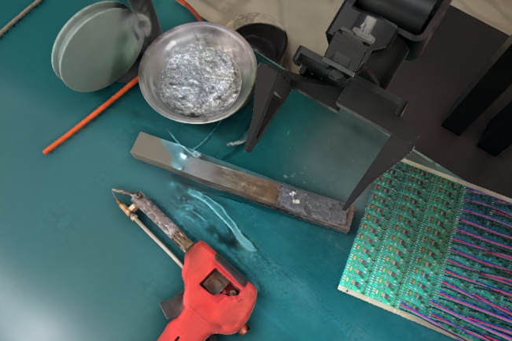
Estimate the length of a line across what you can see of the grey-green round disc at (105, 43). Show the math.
Actual span ≈ 12.8 cm
Edges: (51, 56), (162, 31)
Apparent span = √((162 - 51)² + (56 - 31)²) = 114 px
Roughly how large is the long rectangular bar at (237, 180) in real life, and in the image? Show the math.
Actual span ≈ 25.1 cm
Edges: (133, 144), (351, 221)
Apparent span = √((351 - 133)² + (221 - 144)²) = 231 px
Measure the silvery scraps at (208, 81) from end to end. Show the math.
Actual span ≈ 9.7 cm
Edges: (159, 81), (241, 81)
Apparent span = 241 - 159 = 82 px
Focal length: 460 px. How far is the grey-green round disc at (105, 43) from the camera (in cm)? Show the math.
Distance = focal length · actual span / apparent span = 460 · 12.8 / 114 = 51.6 cm
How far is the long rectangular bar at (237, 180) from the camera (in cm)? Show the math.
Distance = focal length · actual span / apparent span = 460 · 25.1 / 231 = 50.0 cm
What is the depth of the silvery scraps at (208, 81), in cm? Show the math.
Distance = focal length · actual span / apparent span = 460 · 9.7 / 82 = 54.4 cm
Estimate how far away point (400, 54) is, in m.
0.388
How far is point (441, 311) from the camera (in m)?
0.469
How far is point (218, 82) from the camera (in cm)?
54.9
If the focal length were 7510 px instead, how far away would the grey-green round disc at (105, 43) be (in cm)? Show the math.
Distance = focal length · actual span / apparent span = 7510 · 12.8 / 114 = 843.2 cm
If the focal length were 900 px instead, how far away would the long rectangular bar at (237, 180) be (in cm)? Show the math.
Distance = focal length · actual span / apparent span = 900 · 25.1 / 231 = 97.8 cm
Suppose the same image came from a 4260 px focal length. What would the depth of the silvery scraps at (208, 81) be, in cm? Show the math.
Distance = focal length · actual span / apparent span = 4260 · 9.7 / 82 = 503.9 cm
